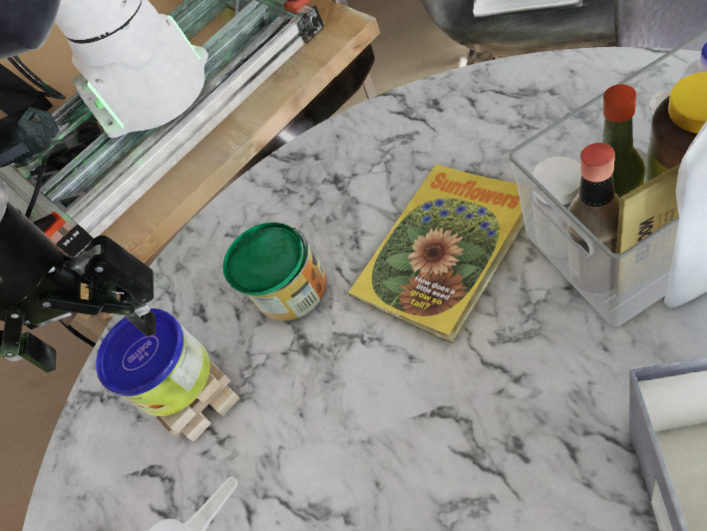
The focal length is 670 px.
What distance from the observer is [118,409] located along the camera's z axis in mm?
734

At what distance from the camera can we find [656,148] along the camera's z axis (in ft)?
1.847

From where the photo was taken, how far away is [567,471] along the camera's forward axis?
56.5 cm

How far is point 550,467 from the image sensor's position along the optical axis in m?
0.571

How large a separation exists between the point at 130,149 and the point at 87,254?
1.772ft

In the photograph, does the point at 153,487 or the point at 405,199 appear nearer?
the point at 153,487

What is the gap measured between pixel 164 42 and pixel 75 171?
0.726 ft

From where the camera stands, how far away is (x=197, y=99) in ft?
3.165

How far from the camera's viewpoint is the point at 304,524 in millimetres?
608

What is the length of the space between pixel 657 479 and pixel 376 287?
332 millimetres

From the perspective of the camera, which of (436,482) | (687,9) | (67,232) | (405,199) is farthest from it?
(687,9)

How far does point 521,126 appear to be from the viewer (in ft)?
2.566

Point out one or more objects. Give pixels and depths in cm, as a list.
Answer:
- yellow tin [178,384]: 62.8 cm
- clear condiment caddy [646,267]: 55.5 cm
- yellow rectangular slab [436,248]: 71.0 cm
- cloudy plastic scoop [165,530]: 61.3 cm
- blue lid [155,354]: 62.2 cm

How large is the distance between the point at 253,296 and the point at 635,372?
0.380m

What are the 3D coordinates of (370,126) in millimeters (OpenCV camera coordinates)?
(22, -176, 854)

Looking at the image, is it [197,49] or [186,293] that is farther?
[197,49]

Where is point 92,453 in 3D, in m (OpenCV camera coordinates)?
(-0.272, 0.196, 0.714)

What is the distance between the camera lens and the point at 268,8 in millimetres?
1039
